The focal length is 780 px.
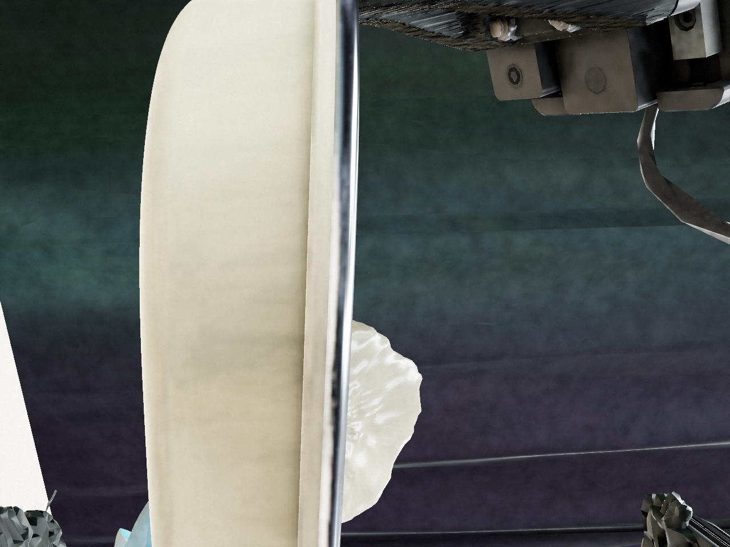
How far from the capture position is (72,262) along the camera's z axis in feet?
4.825

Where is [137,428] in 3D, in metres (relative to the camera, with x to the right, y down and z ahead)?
(-0.487, 0.333, 1.670)

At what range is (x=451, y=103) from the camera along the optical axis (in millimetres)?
1539

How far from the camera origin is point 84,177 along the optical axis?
1500 millimetres

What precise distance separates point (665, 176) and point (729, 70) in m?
1.377

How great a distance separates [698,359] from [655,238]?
30.3 cm

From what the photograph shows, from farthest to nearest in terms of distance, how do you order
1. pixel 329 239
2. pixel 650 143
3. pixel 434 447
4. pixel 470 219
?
1. pixel 434 447
2. pixel 470 219
3. pixel 650 143
4. pixel 329 239

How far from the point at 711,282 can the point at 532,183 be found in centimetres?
41.1

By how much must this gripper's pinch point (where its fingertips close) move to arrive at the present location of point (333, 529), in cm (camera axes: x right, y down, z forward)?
(-0.2, 0.1, 0.8)

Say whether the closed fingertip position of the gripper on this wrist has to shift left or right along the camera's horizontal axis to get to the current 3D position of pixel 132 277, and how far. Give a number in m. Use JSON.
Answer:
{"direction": "left", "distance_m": 0.448}

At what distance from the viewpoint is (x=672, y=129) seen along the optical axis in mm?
1502

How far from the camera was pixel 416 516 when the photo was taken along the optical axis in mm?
1837

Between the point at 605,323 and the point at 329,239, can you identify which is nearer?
the point at 329,239

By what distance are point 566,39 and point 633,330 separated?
142.0cm

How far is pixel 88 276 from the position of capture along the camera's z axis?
4.916 ft

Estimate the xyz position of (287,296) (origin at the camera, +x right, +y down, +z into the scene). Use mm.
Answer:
(-10, 3, 101)

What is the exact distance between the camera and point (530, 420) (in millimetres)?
1669

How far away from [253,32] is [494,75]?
12.6cm

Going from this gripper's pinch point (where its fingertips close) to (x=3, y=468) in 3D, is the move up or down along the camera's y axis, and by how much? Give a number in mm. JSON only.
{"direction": "down", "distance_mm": 94}

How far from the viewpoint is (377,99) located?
5.068 ft

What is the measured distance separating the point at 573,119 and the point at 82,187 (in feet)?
3.136

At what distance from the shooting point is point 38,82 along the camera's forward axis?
4.996ft

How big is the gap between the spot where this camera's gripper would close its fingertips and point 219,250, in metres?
0.042

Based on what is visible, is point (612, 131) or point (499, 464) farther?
point (499, 464)

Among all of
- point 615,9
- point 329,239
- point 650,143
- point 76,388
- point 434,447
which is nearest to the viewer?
point 329,239

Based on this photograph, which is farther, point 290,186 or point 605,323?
point 605,323

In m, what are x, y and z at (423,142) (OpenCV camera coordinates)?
(0.112, -0.251, 1.494)
